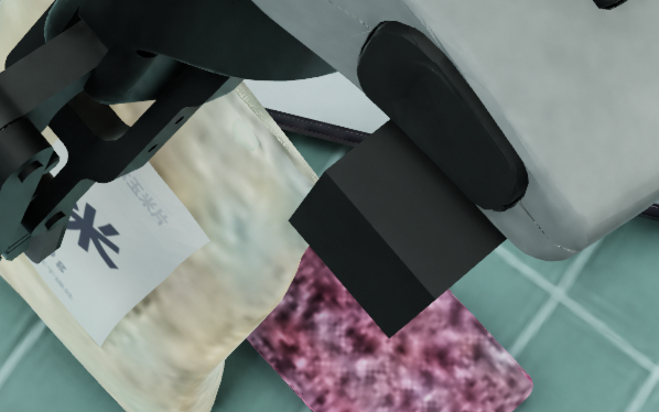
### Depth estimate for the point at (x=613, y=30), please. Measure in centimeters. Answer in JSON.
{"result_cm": 23.6}

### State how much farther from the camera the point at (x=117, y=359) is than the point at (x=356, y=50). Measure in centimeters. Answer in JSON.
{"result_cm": 22.2}

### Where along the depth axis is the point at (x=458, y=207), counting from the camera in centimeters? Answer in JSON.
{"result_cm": 25.4}

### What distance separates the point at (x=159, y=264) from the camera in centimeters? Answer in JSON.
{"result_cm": 42.9}

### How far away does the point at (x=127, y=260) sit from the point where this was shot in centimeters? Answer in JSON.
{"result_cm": 43.6}

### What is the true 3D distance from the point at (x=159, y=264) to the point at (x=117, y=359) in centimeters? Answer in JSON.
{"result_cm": 4.9}

